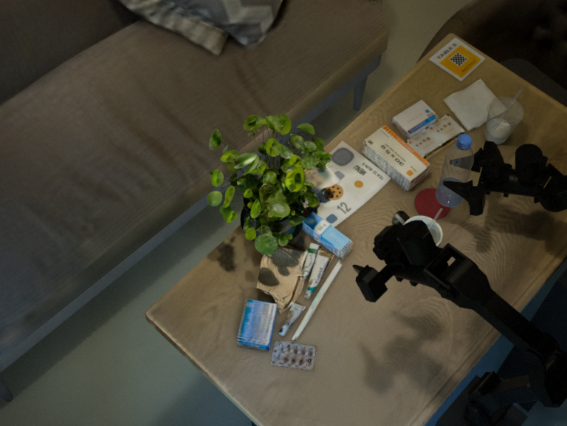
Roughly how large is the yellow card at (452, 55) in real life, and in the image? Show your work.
Real span ~ 11.1 cm
Edge pixels: (441, 48), (473, 70)
Apparent span = sqrt((473 - 441)**2 + (70 - 48)**2) = 39 px
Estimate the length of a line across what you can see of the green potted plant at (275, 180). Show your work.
Real span ~ 25.5 cm
Edge pixels: (274, 252), (276, 140)
Apparent span = sqrt((276 - 274)**2 + (252 - 140)**2) = 112 px
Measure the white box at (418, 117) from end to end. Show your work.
Real span ~ 10.5 cm
Edge pixels: (398, 130), (431, 109)
Apparent span = sqrt((431 - 398)**2 + (130 - 109)**2) = 39 px
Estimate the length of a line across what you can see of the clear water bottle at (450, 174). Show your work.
Real span ~ 6.2 cm
Edge pixels: (441, 172), (468, 179)
Apparent span = sqrt((468 - 441)**2 + (179 - 172)**2) = 28 px
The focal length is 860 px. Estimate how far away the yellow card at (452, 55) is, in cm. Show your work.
Distance from the camera = focal length * real span / apparent span = 860 * 11.1 / 39 = 244.8 cm
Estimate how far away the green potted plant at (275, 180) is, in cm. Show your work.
Distance from the camera = focal length * real span / apparent span = 860 * 25.5 / 112 = 195.8 cm
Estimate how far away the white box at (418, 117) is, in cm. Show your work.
Distance from the camera = focal length * real span / apparent span = 860 * 10.5 / 39 = 231.5 cm
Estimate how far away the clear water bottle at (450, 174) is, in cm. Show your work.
Distance from the camera = focal length * real span / apparent span = 860 * 6.2 / 28 = 190.4 cm
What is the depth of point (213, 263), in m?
2.056
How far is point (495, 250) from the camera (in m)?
2.083
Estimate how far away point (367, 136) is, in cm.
224.8
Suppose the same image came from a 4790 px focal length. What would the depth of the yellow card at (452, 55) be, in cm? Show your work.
Distance from the camera = focal length * real span / apparent span = 4790 * 11.1 / 39 = 1363.3 cm
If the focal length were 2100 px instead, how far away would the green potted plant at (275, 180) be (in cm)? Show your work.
Distance from the camera = focal length * real span / apparent span = 2100 * 25.5 / 112 = 478.1 cm
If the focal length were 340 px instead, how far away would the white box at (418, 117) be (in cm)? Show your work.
Distance from the camera = focal length * real span / apparent span = 340 * 10.5 / 39 = 91.5 cm
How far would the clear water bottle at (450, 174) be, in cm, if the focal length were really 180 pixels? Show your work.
Distance from the camera = focal length * real span / apparent span = 180 * 6.2 / 28 = 39.9 cm
